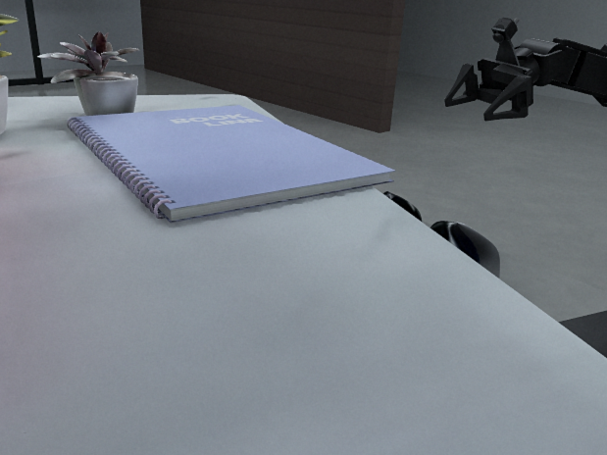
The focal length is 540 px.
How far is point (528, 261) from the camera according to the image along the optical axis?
6.545ft

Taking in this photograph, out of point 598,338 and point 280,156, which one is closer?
point 280,156

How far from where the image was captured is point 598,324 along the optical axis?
1167mm

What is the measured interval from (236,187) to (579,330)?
3.385ft

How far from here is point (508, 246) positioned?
210.6 centimetres

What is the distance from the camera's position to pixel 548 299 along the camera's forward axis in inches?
68.69

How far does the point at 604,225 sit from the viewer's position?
236.6 cm

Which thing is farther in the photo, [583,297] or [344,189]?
[583,297]

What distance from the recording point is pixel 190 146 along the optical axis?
0.441m

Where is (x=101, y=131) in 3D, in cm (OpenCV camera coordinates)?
(-17.6, -8.3, 46.9)

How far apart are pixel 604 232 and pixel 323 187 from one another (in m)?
2.288

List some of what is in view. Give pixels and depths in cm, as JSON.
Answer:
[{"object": "light purple spiral notebook", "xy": [254, 156], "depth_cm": 42.6}, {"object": "pinkish leaf plant", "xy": [91, 83], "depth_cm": 52.5}]

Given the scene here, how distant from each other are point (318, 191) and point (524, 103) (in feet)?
2.012

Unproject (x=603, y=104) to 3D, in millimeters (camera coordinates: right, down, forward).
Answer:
(568, -233, 1016)

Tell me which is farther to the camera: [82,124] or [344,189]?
[82,124]

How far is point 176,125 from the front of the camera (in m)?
0.505

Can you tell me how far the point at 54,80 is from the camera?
1.667 ft

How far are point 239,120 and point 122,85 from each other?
4.80 inches
